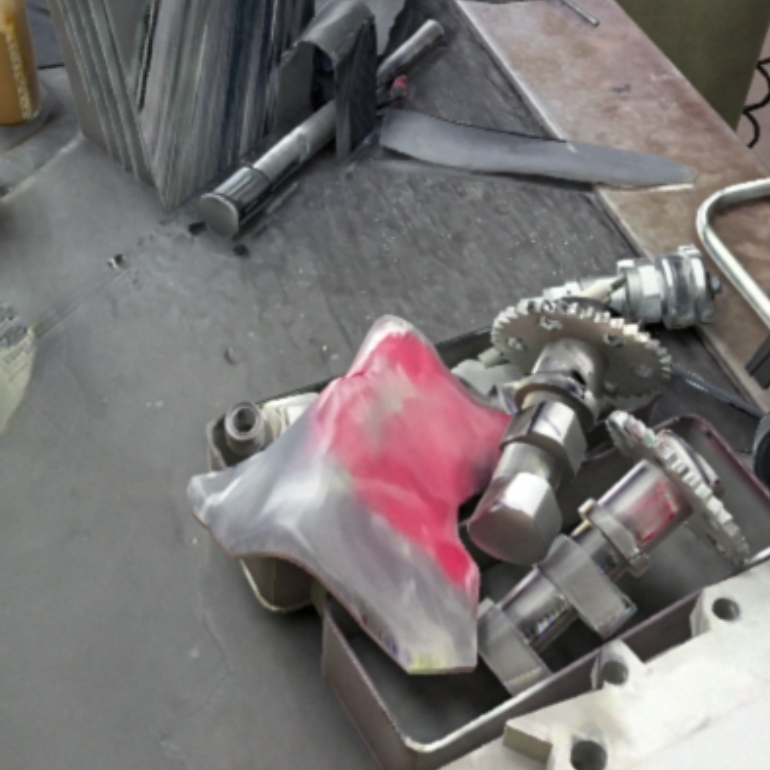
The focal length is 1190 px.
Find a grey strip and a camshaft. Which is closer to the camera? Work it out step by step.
Grey strip: pixel (583, 157), depth ~ 63.6 cm
Camshaft: pixel (677, 485), depth ~ 40.5 cm
Comparison: 40.5 < 63.6
Answer: camshaft
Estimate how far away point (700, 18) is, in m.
1.057
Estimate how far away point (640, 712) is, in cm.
35.8
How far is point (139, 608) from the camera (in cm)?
42.5
